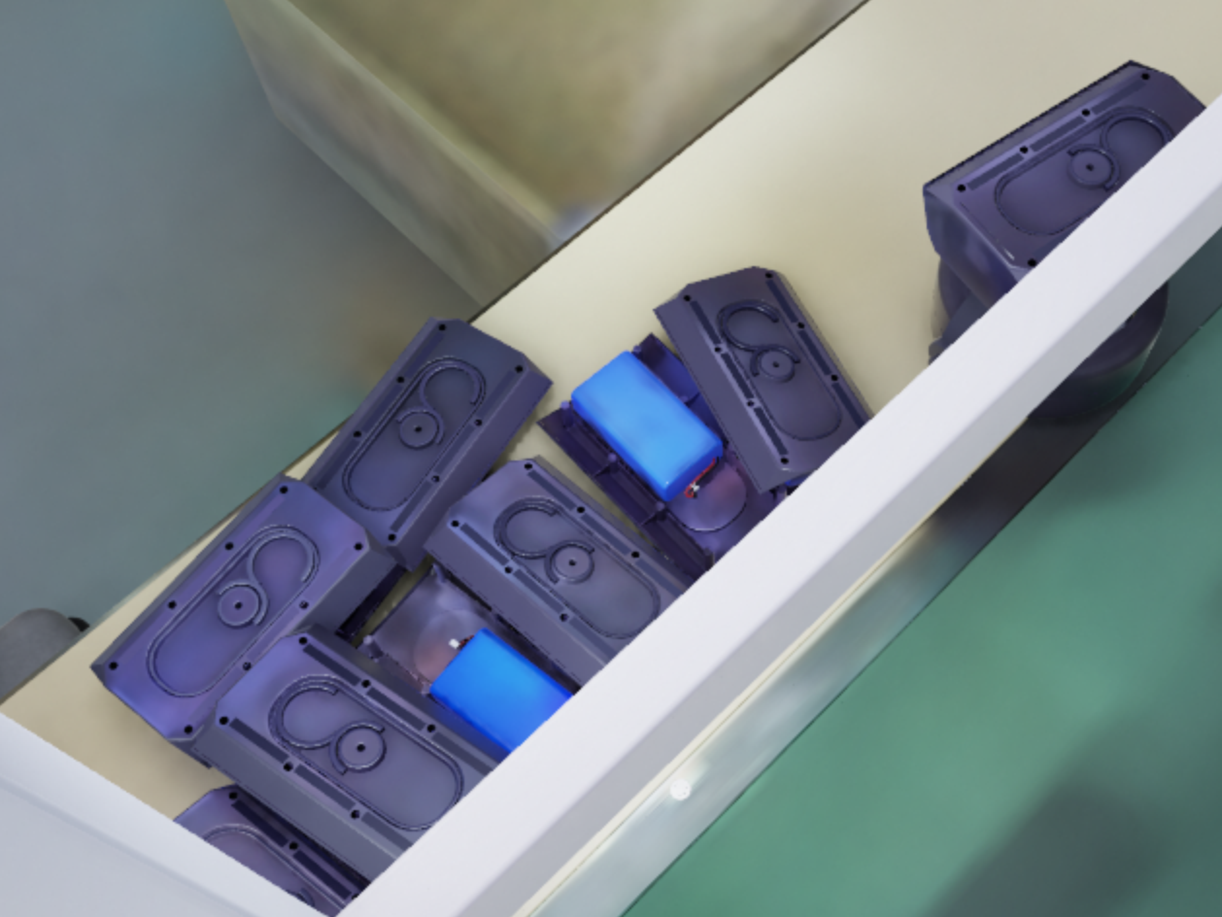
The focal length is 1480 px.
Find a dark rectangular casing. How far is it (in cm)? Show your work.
Pixel: (210, 630)
Edges: (145, 720), (340, 509)
Size in pixels = sqrt((340 - 145)**2 + (720 - 509)**2) = 287 px
Actual size ~ 17.2 cm
Depth = focal length * actual size / size in pixels = 1480 * 17.2 / 287 = 88.7 cm
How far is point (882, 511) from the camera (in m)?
0.556
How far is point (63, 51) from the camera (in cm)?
219.1
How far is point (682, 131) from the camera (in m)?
1.617
